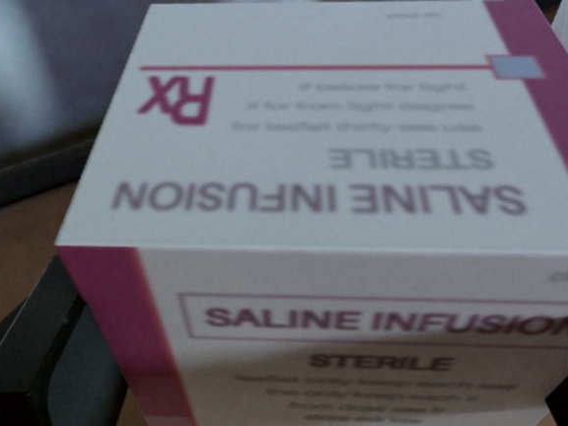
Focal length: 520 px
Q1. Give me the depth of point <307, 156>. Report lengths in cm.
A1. approximately 7.2 cm

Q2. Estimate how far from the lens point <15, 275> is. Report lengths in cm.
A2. approximately 20.6 cm

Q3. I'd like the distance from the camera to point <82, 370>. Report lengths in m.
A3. approximately 0.070 m

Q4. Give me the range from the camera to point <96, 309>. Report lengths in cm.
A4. approximately 7.2 cm

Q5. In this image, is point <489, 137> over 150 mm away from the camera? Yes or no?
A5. no

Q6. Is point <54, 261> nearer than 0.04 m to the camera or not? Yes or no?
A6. no

